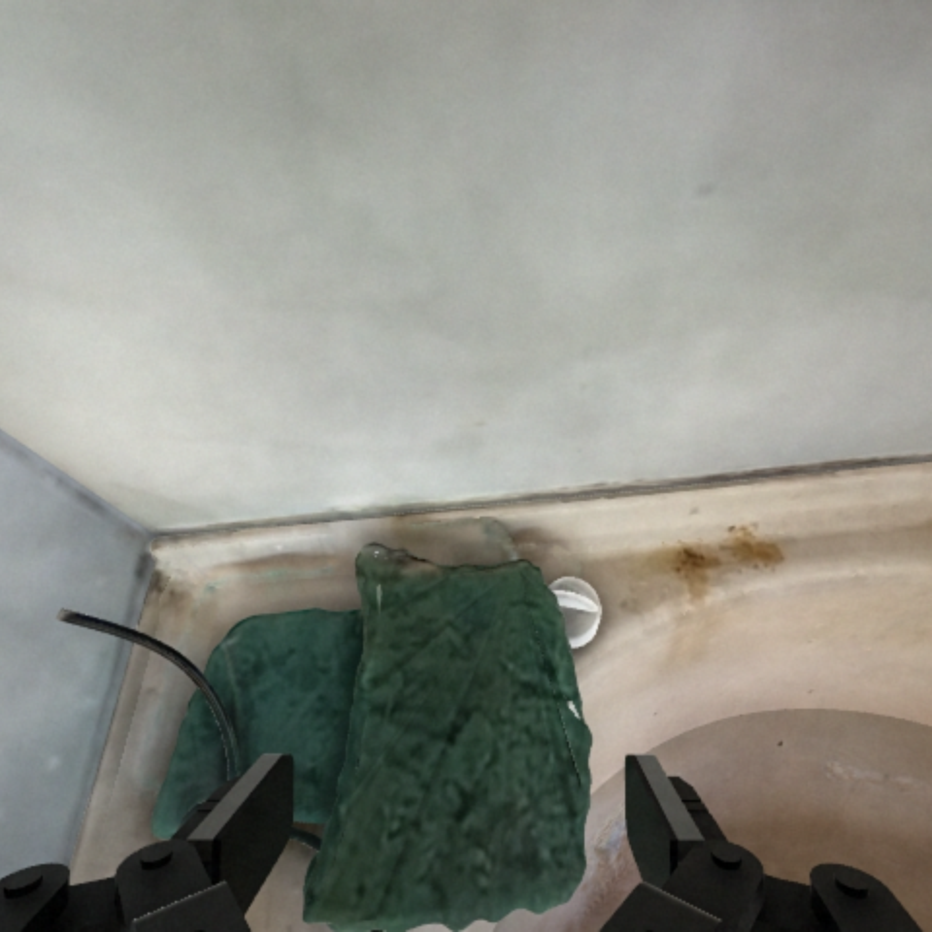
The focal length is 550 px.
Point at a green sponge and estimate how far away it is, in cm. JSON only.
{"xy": [498, 812], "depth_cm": 15.9}
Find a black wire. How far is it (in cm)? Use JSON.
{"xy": [115, 632], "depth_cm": 15.9}
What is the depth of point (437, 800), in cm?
15.7
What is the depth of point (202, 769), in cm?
18.3
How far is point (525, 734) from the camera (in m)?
0.172
